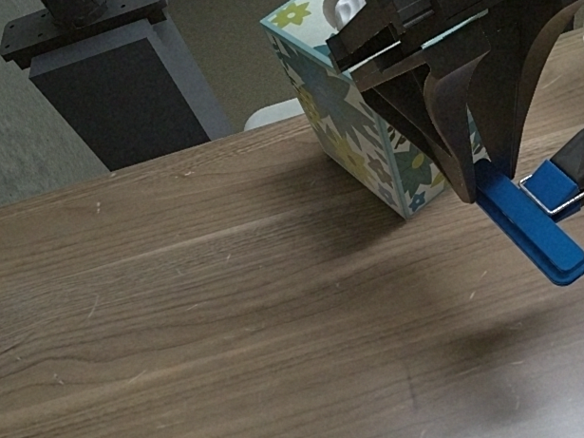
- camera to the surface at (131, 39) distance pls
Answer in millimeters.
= 685
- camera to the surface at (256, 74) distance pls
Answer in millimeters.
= 2019
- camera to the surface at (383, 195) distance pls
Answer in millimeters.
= 425
